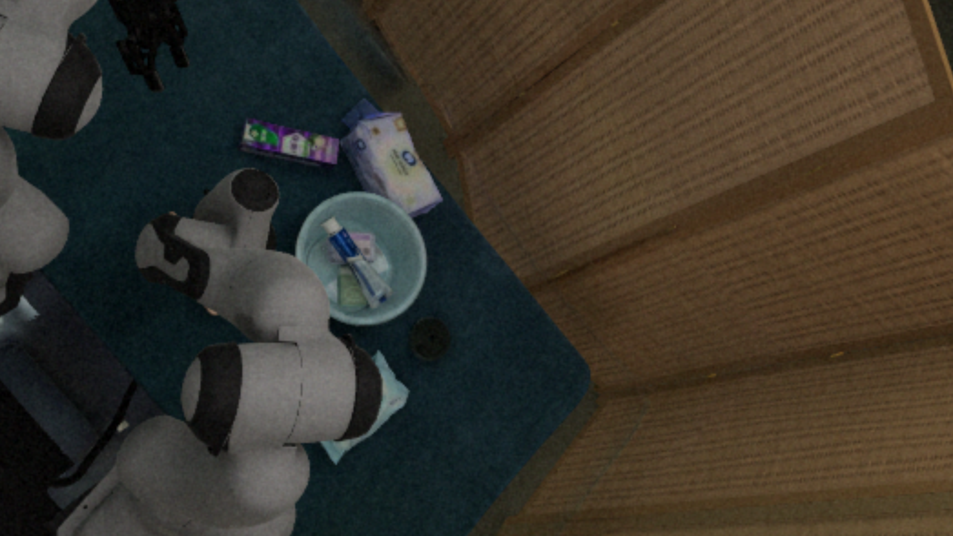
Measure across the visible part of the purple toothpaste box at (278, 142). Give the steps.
True span ≈ 18.6 cm
Opposite edges: (240, 133), (336, 156)
Span in pixels = √((336 - 240)² + (156 - 133)²) = 99 px
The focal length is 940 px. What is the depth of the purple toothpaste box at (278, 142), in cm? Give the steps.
Distance = focal length × true span / span in pixels = 940 × 18.6 / 99 = 176.6 cm
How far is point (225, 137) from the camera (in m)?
1.806
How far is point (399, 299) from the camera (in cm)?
182.9
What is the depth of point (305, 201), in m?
1.852
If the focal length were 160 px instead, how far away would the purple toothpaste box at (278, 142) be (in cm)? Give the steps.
Distance = focal length × true span / span in pixels = 160 × 18.6 / 99 = 30.1 cm
